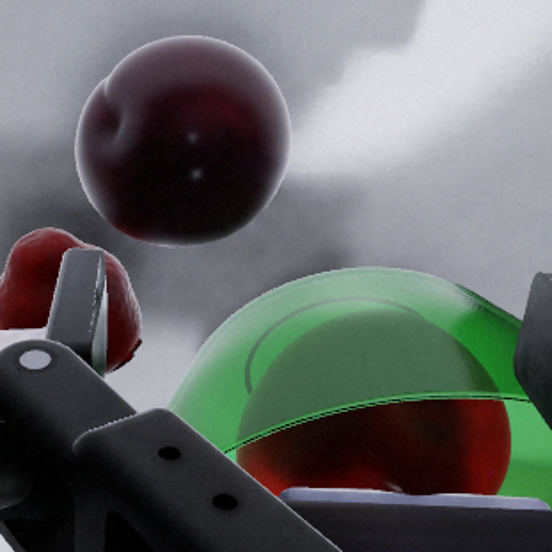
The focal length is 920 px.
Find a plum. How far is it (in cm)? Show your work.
Location: (222, 149)
Endpoints: (106, 220), (261, 65)
Size in pixels = √((261 - 106)² + (220 - 65)²) = 219 px
Real size ≈ 5.2 cm
Depth = focal length × real size / size in pixels = 920 × 5.2 / 219 = 21.8 cm
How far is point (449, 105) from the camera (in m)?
0.252
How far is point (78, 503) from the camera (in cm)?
10.3
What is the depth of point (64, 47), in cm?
24.0
